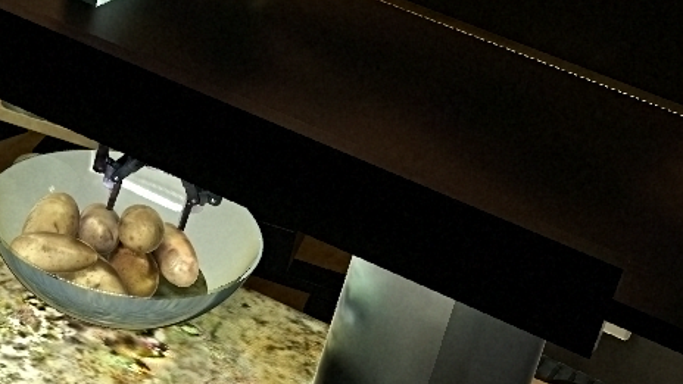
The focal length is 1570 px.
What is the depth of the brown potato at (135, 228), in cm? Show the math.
Actual size ≈ 5.0 cm
Edge pixels: (118, 228), (164, 228)
Apparent size = 164 - 118 = 46 px
Depth = focal length · actual size / apparent size = 1570 · 5.0 / 46 = 170.7 cm
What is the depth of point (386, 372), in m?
1.073
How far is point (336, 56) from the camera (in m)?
1.052
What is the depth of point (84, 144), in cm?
214.8
